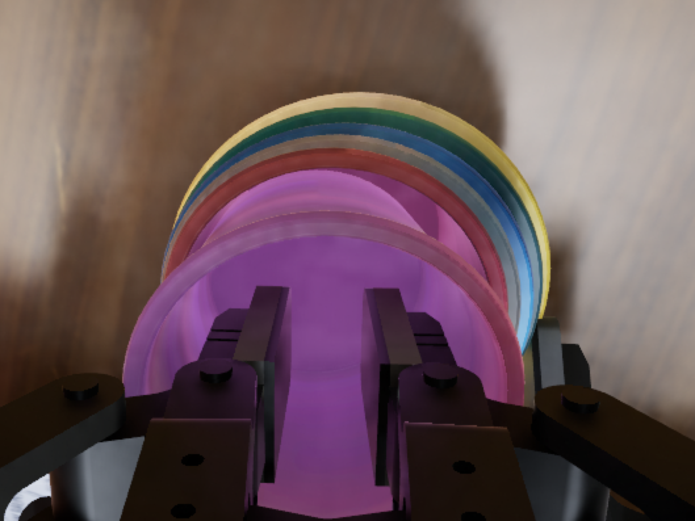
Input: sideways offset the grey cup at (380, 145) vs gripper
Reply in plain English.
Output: Roughly 0.010 m right.
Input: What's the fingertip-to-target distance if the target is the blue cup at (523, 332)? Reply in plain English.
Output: It's 0.044 m.
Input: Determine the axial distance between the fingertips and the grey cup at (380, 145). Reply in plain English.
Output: Roughly 0.011 m.
